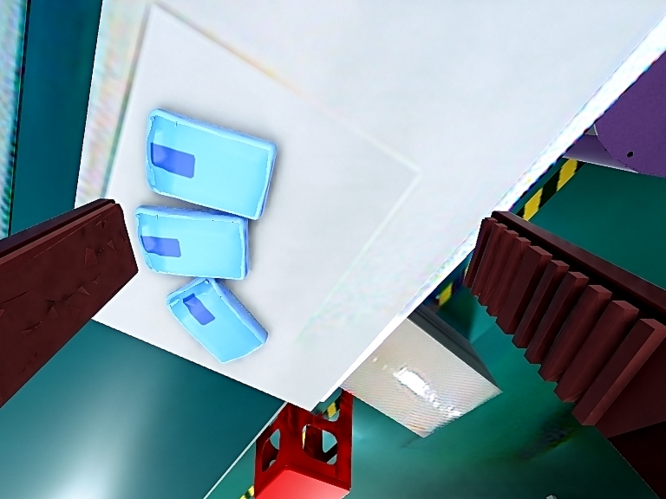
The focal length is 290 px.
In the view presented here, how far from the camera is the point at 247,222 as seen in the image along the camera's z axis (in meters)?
0.246

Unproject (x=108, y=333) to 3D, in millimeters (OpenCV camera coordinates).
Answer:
(-276, 103, 319)

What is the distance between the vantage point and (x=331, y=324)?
30.8 centimetres

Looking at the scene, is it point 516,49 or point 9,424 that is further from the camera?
point 9,424

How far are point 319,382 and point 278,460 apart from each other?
0.926m

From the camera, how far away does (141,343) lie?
330 mm

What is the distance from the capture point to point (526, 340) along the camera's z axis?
2.52 inches

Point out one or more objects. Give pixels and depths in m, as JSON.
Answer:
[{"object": "light blue product", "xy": [200, 175], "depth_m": 0.212}]

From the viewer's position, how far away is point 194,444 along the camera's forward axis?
0.427 m

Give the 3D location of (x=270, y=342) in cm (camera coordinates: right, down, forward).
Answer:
(-7.4, 10.5, 31.5)

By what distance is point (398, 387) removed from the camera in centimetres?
110.7

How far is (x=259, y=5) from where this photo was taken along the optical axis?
0.183 metres

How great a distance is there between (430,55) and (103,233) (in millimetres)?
227

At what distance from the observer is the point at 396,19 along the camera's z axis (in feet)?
0.639

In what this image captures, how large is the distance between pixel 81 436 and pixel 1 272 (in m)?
0.583

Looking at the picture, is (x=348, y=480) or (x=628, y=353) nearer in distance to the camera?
(x=628, y=353)

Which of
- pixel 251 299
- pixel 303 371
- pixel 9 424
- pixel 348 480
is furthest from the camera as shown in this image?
pixel 348 480

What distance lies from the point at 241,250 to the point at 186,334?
139 millimetres
